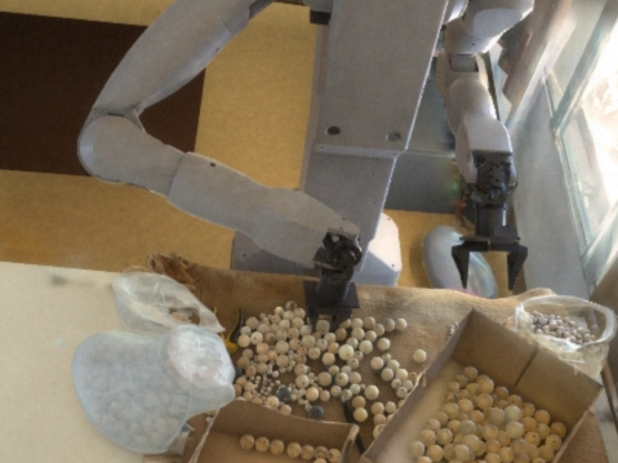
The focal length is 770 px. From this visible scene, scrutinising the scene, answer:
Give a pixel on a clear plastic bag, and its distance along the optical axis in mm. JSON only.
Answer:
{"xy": [151, 305], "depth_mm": 1439}

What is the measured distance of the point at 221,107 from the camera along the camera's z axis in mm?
3154

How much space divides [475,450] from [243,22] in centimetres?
85.7

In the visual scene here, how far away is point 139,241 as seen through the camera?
2640 millimetres

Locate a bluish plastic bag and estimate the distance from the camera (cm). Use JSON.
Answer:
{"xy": [159, 383], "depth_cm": 127.4}

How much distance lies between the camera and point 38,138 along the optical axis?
9.532 feet

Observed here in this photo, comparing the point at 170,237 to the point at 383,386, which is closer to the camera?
the point at 383,386

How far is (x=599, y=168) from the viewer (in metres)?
2.40

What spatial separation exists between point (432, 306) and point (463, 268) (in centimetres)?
18.0

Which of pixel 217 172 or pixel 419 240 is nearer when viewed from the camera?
pixel 217 172

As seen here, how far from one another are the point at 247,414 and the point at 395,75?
656mm

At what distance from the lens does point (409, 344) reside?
1.55 m

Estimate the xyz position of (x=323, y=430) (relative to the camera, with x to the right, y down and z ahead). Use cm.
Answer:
(2.4, 34.0, 131.5)

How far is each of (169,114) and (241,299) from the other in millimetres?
1671

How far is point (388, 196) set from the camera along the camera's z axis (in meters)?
2.82

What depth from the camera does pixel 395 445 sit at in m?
1.39

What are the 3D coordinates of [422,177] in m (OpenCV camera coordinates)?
(0.403, -0.192, 2.744)

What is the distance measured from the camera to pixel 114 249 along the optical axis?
2606 millimetres

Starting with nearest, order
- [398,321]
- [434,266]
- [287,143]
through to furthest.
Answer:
[398,321] < [434,266] < [287,143]
